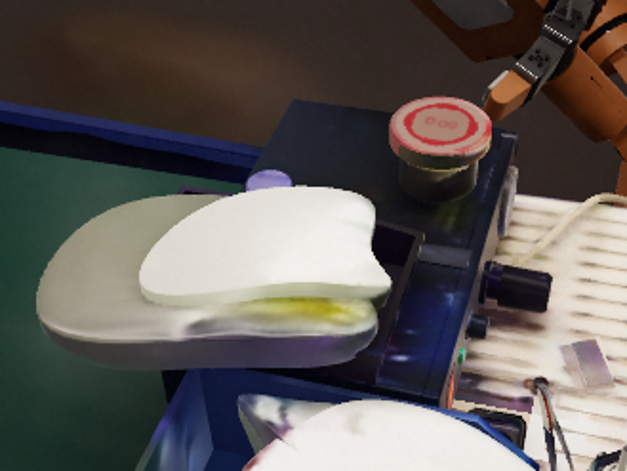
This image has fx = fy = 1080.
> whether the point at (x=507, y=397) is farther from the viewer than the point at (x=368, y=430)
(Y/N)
Y
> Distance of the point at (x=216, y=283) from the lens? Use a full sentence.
The distance from the camera to the point at (x=216, y=283) is 572 mm.
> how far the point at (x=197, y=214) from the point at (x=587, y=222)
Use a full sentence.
A straight line from the point at (x=197, y=214) to the point at (x=587, y=222) would be 311 mm long.
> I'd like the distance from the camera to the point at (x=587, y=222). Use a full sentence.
The camera is separated from the point at (x=587, y=222) by 784 mm.
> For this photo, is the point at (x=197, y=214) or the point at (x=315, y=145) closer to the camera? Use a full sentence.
Comparing how far the point at (x=197, y=214) and the point at (x=315, y=145) are from the camera, the nearer is the point at (x=197, y=214).
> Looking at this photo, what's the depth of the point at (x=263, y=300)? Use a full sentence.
By my estimate, the point at (x=263, y=300) is 574 mm from the camera.
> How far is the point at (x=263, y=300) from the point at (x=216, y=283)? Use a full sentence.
Going straight from the point at (x=263, y=300) to the point at (x=216, y=283) covers 27 mm.
